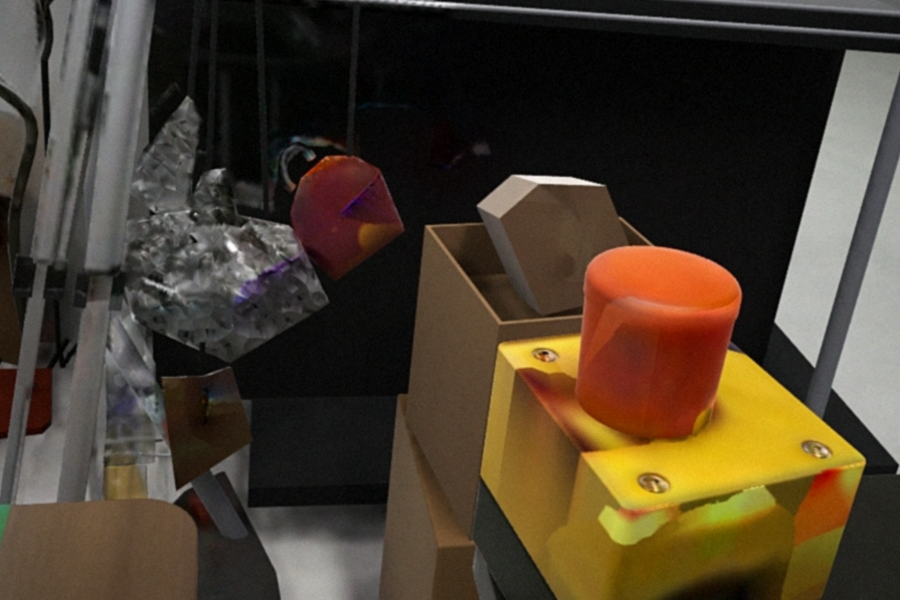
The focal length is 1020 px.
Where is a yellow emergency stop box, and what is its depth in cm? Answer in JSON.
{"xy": [640, 449], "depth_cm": 23.7}
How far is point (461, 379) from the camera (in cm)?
93.3
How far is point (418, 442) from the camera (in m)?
1.061
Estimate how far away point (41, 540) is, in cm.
31.2
